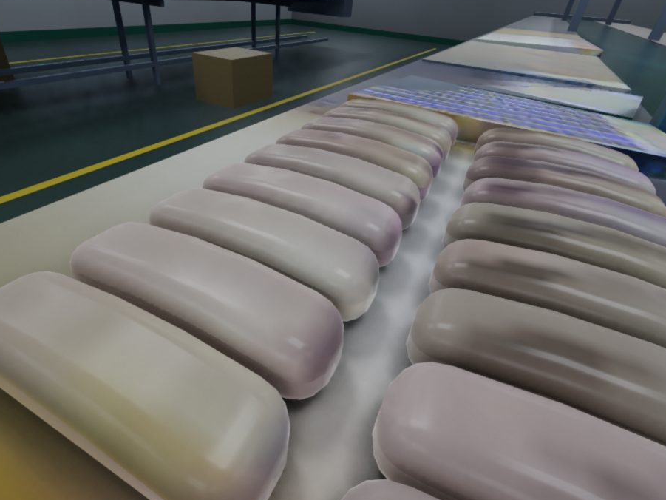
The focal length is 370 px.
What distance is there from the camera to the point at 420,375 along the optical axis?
93mm

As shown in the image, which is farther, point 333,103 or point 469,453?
point 333,103

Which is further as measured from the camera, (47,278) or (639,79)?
(639,79)

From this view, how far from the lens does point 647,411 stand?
90 mm

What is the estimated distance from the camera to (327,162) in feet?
0.60

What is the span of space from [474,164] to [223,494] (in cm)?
20.6

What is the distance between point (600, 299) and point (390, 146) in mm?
129

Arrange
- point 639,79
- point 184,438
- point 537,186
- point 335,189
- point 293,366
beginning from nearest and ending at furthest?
point 184,438 → point 293,366 → point 335,189 → point 537,186 → point 639,79

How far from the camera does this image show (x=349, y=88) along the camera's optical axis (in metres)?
0.44

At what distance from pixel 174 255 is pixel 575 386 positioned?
114 millimetres

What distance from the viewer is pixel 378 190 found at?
171 mm

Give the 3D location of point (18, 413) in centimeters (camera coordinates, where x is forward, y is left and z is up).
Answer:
(9.3, 8.3, -4.3)

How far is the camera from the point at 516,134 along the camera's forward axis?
0.843ft

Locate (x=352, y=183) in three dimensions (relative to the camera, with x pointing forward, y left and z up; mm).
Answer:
(174, -9, 32)

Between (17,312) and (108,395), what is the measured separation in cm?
4.0

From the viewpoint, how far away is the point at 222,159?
0.23 metres

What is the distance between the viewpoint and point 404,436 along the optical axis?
8.1 cm
